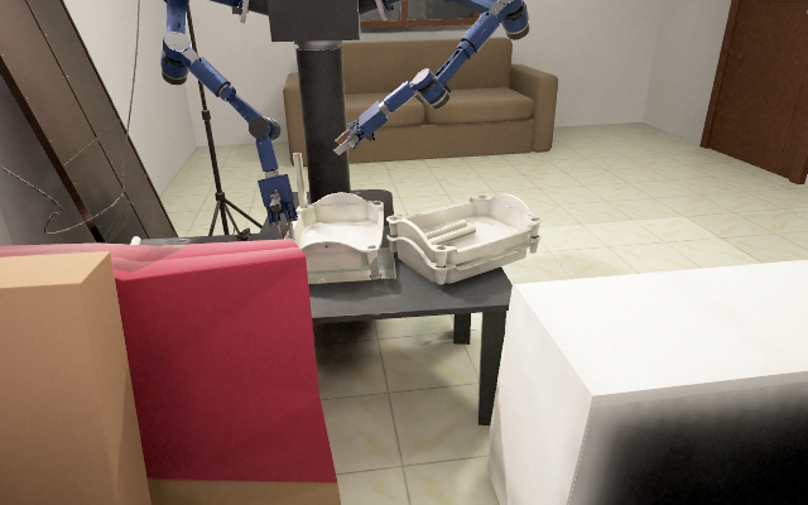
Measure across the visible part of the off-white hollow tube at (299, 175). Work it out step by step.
Real size ≈ 18.0 cm
Opposite edges: (296, 152), (304, 208)
Size in pixels = √((304 − 296)² + (208 − 152)²) = 57 px
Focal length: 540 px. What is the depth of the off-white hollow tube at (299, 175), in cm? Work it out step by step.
Depth = focal length × real size / size in pixels = 540 × 18.0 / 57 = 170.5 cm
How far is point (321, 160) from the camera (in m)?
1.971
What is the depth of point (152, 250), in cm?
120.0
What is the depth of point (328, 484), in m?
1.239
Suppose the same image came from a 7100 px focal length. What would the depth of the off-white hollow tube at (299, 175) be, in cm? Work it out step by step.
Depth = focal length × real size / size in pixels = 7100 × 18.0 / 57 = 2242.1 cm
